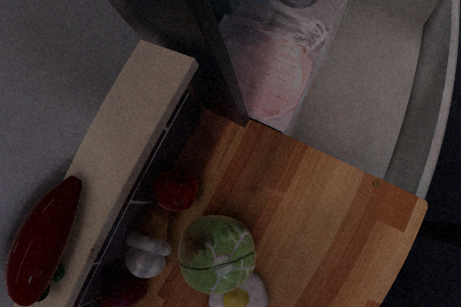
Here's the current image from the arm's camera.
[request] Can I get the width of the red toy vegetable @ column 173, row 189? [cm] Format: JSON
[reply] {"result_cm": 4}
[request] Next, the distance between the red toy vegetable @ column 173, row 189 and the green toy cabbage @ column 233, row 277. [cm] Format: JSON
[reply] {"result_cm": 9}
[request] what depth is the green toy cabbage @ column 233, row 277 at
[cm] Format: JSON
[reply] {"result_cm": 18}
[request] i need the depth for the red toy vegetable @ column 173, row 189
[cm] Format: JSON
[reply] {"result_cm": 23}
